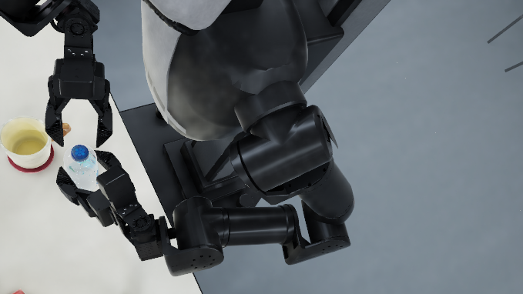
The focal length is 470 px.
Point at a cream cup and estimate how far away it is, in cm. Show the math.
Pixel: (21, 140)
Edges: (13, 117), (39, 166)
Size in pixels = sqrt((39 - 13)^2 + (166 - 117)^2) = 55 px
True size ≈ 12.4 cm
Distance = focal length * true size / size in pixels = 470 * 12.4 / 55 = 106.0 cm
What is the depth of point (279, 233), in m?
0.912
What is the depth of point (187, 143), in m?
1.570
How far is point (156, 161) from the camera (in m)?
1.623
